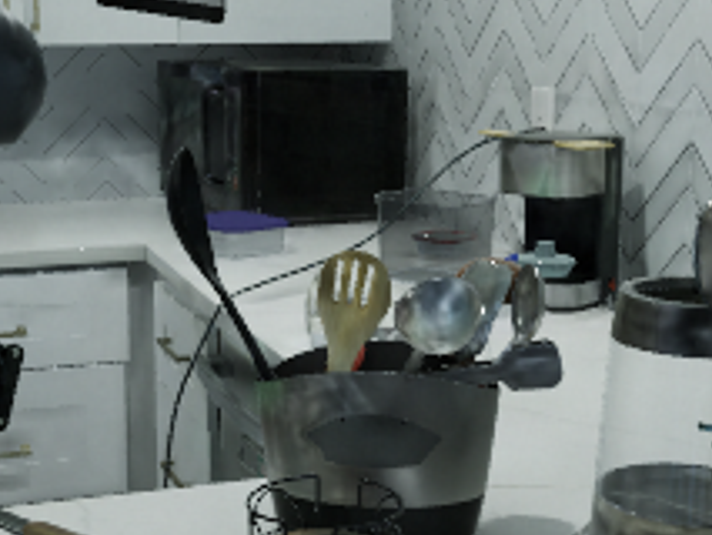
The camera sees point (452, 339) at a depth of 106 centimeters.
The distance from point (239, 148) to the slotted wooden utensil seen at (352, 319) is 171 centimeters.
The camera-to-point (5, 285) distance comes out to 257 centimeters.
